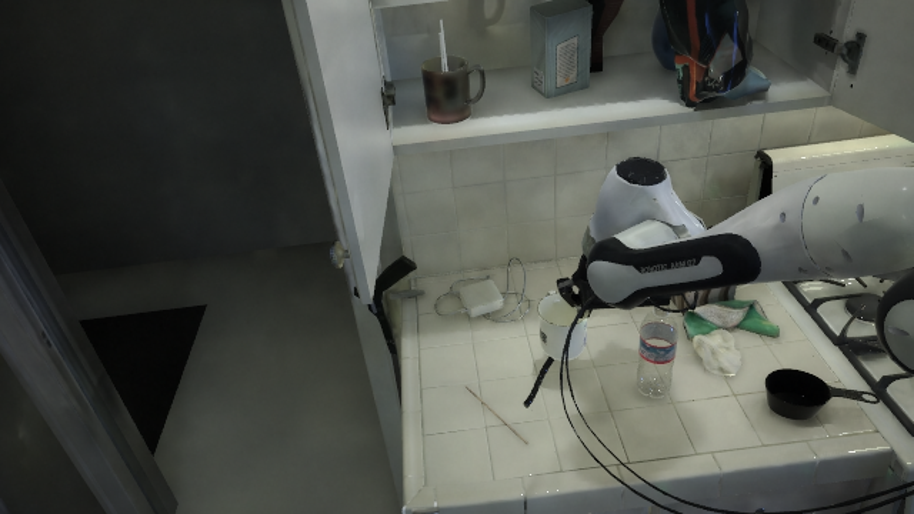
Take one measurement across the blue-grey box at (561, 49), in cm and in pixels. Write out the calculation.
Actual size ≈ 10.0 cm
Edges: (531, 49), (590, 49)
Size in the image = 590 - 531 = 59 px
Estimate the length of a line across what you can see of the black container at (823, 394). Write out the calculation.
Actual size ≈ 17.5 cm
Edges: (767, 394), (876, 394)
Size in the image = 876 - 767 = 109 px
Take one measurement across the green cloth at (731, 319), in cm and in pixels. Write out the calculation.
Actual size ≈ 17.0 cm
Edges: (682, 321), (768, 318)
Size in the image = sqrt((768 - 682)^2 + (321 - 318)^2) = 86 px
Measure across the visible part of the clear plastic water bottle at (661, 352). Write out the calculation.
Actual size ≈ 6.0 cm
Edges: (638, 351), (675, 354)
Size in the image = sqrt((675 - 638)^2 + (354 - 351)^2) = 37 px
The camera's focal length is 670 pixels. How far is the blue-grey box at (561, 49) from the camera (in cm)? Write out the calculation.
Distance from the camera = focal length * actual size / size in the image = 670 * 10.0 / 59 = 113.6 cm
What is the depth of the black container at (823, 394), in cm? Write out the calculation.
Distance from the camera = focal length * actual size / size in the image = 670 * 17.5 / 109 = 107.6 cm
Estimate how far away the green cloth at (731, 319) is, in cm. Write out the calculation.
Distance from the camera = focal length * actual size / size in the image = 670 * 17.0 / 86 = 132.4 cm
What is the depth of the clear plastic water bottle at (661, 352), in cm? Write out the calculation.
Distance from the camera = focal length * actual size / size in the image = 670 * 6.0 / 37 = 108.6 cm
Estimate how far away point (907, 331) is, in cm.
54.8
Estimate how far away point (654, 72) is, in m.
1.201
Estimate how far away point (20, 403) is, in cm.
164.0
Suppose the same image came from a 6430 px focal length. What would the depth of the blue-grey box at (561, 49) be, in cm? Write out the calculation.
Distance from the camera = focal length * actual size / size in the image = 6430 * 10.0 / 59 = 1089.8 cm
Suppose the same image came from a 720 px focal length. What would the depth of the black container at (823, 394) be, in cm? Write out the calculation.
Distance from the camera = focal length * actual size / size in the image = 720 * 17.5 / 109 = 115.6 cm
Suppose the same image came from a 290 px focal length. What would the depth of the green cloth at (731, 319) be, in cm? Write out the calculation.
Distance from the camera = focal length * actual size / size in the image = 290 * 17.0 / 86 = 57.3 cm
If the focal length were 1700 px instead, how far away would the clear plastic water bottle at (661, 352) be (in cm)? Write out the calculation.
Distance from the camera = focal length * actual size / size in the image = 1700 * 6.0 / 37 = 275.7 cm
